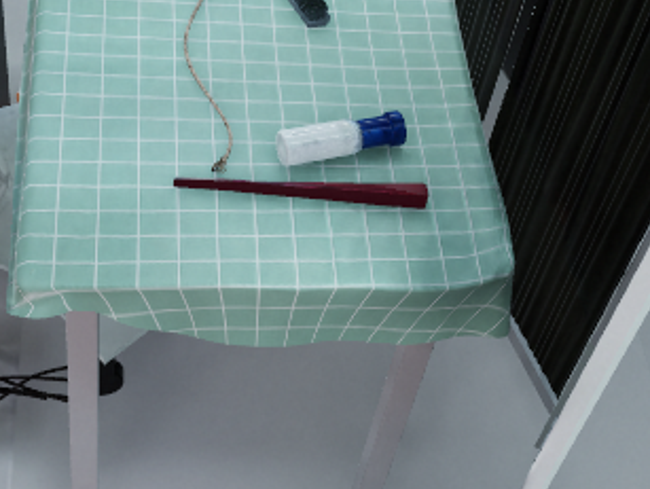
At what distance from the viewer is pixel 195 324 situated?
156.7 cm

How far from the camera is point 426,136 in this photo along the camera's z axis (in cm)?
171.8

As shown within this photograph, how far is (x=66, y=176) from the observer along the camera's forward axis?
5.209 ft

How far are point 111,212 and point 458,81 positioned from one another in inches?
21.25

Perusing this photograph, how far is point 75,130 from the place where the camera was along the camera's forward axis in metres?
1.639

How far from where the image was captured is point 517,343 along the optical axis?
2.307 m

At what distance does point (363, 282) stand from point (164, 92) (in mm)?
394

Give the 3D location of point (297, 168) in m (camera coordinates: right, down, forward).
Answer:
(-0.035, -0.099, 1.648)

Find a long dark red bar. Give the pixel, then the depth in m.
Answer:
(341, 191), 1.606 m

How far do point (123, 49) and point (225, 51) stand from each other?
0.452 ft

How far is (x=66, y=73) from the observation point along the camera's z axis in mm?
1700

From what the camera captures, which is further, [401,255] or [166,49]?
[166,49]

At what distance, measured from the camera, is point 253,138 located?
65.78 inches

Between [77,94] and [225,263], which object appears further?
[77,94]

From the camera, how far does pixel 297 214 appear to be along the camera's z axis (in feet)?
5.247

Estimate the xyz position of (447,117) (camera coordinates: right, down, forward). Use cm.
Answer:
(17.0, -17.6, 174.3)

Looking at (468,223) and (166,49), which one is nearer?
(468,223)
